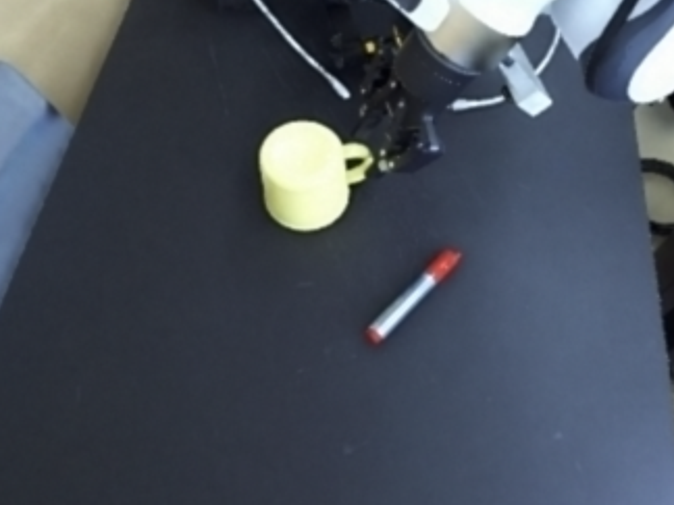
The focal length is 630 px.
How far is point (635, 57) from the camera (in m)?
0.489
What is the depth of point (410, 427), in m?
0.609
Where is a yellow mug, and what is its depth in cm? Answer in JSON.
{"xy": [292, 196], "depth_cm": 65.3}
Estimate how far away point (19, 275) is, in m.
0.662
